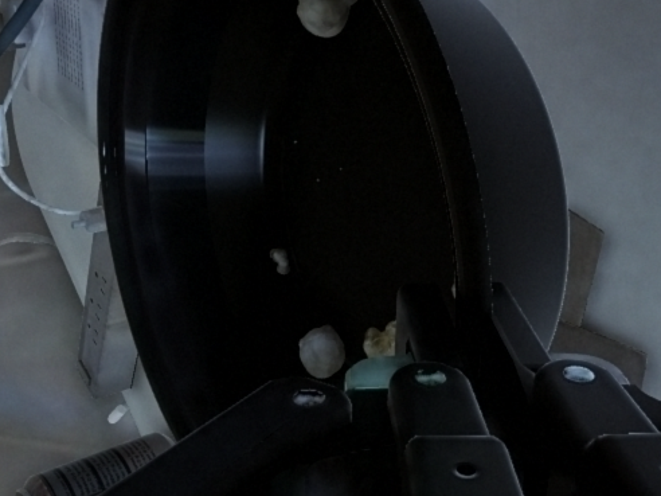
Prompt: Estimate the left/right move needed to align the gripper with the power cable at [32, 3]. In inches, please.
Response: Left by 6.8 inches

Prompt: Along the approach direction, how far is the power cable at [32, 3] past the fingertips in inches?
Response: Around 14.3 inches

Prompt: In the wrist cam, what up/down offset separates the end effector's pointing axis from the power cable at [32, 3] in inches?
Response: Up by 1.3 inches

